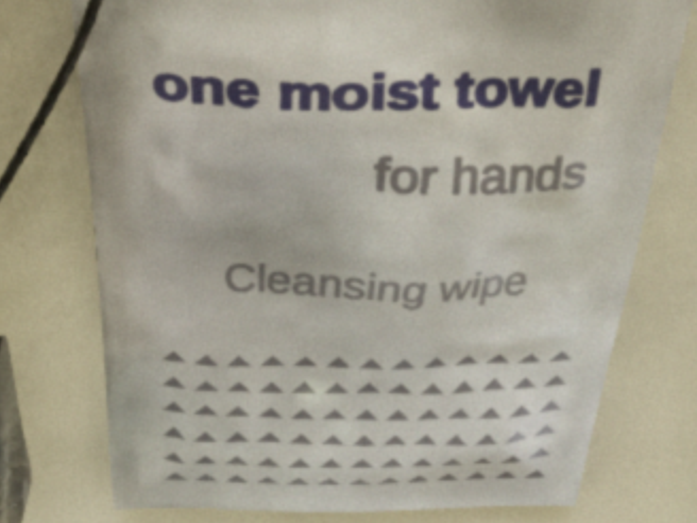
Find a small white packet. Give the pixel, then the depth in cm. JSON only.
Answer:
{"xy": [411, 137], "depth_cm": 12.7}

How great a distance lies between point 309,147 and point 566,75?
29 millimetres

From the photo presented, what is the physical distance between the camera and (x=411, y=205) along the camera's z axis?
0.13 m

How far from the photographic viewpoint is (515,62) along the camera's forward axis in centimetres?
12.4

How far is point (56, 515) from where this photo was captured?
0.16m

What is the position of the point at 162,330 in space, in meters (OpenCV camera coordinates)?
(-0.024, 0.009, 0.143)

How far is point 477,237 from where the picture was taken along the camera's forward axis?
13.5cm

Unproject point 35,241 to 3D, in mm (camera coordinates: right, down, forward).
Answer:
(-38, -2, 136)

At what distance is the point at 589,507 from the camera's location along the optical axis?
169 mm

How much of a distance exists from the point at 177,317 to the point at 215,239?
0.01 metres

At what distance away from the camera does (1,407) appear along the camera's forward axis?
0.11 meters

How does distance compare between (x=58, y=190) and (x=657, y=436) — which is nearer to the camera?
(x=58, y=190)

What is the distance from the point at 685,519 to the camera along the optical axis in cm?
17.2

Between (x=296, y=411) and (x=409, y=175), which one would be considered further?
(x=296, y=411)

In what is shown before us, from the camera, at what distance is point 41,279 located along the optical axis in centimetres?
13.9

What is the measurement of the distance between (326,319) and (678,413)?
52mm
